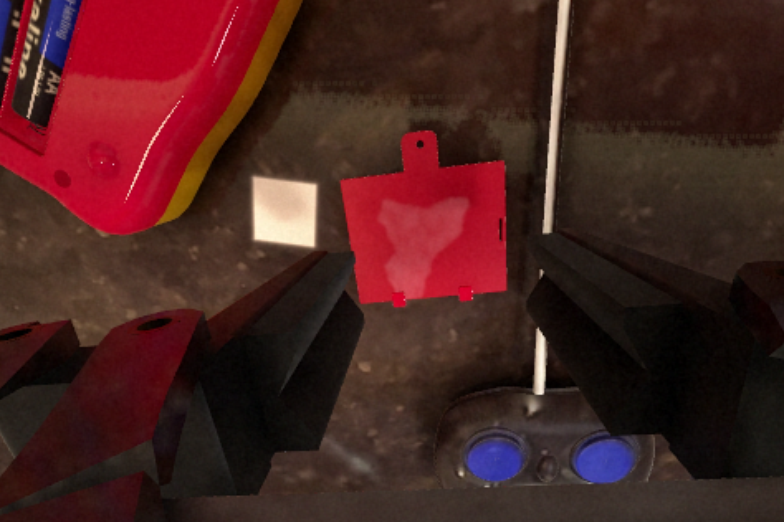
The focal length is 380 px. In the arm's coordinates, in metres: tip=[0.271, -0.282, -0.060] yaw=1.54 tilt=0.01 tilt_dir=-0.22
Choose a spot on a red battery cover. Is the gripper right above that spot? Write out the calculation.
Red battery cover: at (447, 237)
Going straight down, the gripper lands at: (437, 249)
Offset right in the image ~ 0.004 m
Offset up in the image ~ 0.004 m
Image right, in the arm's axes = (cos(yaw), sin(yaw)) = (cos(1.54), sin(1.54)) = (0.031, 1.000)
Image up, in the arm's axes = (-sin(yaw), cos(yaw)) = (-1.000, 0.031)
Move = offset right * image right + offset up * image up = 0.004 * (0.031, 1.000) + 0.004 * (-1.000, 0.031) = (-0.004, 0.004) m
Target = tip + move = (0.271, -0.282) + (-0.004, 0.004) = (0.267, -0.278) m
Distance to move = sqrt((-0.004)**2 + 0.004**2) = 0.006 m
Lined up (within 0.02 m)? 0.006 < 0.02, so yes
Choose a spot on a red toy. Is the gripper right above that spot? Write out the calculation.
Red toy: at (126, 119)
Going straight down, the gripper lands at: (437, 249)
Offset right in the image ~ -0.085 m
Offset up in the image ~ 0.050 m
Image right, in the arm's axes = (cos(yaw), sin(yaw)) = (cos(1.54), sin(1.54)) = (0.031, 1.000)
Image up, in the arm's axes = (-sin(yaw), cos(yaw)) = (-1.000, 0.031)
Move = offset right * image right + offset up * image up = -0.085 * (0.031, 1.000) + 0.050 * (-1.000, 0.031) = (-0.053, -0.083) m
Target = tip + move = (0.271, -0.282) + (-0.053, -0.083) = (0.218, -0.365) m
Distance to move = sqrt((-0.053)**2 + (-0.083)**2) = 0.098 m
Lined up (within 0.02 m)? 0.098 >= 0.02, so no
